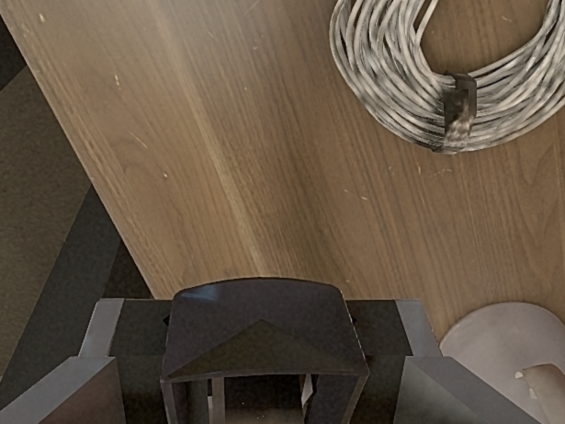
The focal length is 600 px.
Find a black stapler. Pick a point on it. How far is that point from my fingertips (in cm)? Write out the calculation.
Where the fingertips would meet: pixel (258, 320), depth: about 12.0 cm
Black stapler: pixel (242, 360), depth: about 8.9 cm
Ahead = object depth - fingertip depth = 8.9 - 12.0 = -3.1 cm
Right of the fingertips: about -0.3 cm
Down from the fingertips: about 0.0 cm
Straight-line distance = sqrt(ahead^2 + right^2 + down^2) = sqrt((-3.1)^2 + (-0.3)^2 + 0.0^2) = 3.1 cm
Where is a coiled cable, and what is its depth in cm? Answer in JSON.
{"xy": [456, 108], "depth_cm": 43.5}
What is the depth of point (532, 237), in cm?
56.1
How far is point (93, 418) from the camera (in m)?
0.098
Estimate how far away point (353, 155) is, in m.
0.517
